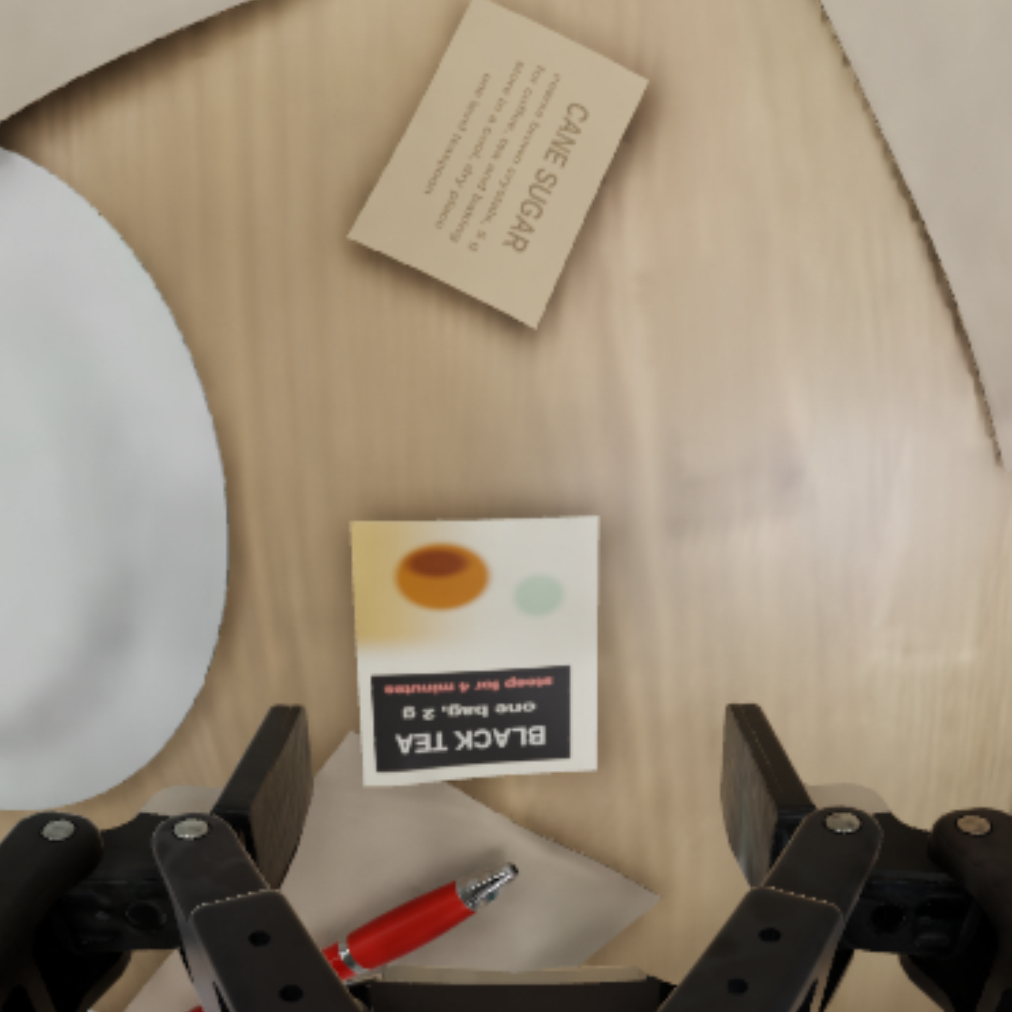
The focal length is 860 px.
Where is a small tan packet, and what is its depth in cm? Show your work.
Location: (544, 129)
Edges: (442, 280), (561, 35)
Size in pixels = √((561 - 442)² + (280 - 35)²) = 272 px
True size ≈ 6.0 cm
Depth = focal length × true size / size in pixels = 860 × 6.0 / 272 = 19.0 cm
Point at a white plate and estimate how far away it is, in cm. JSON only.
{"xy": [45, 456], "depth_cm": 17.7}
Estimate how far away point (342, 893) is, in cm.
19.8
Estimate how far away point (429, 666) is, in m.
0.19
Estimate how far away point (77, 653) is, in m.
0.18
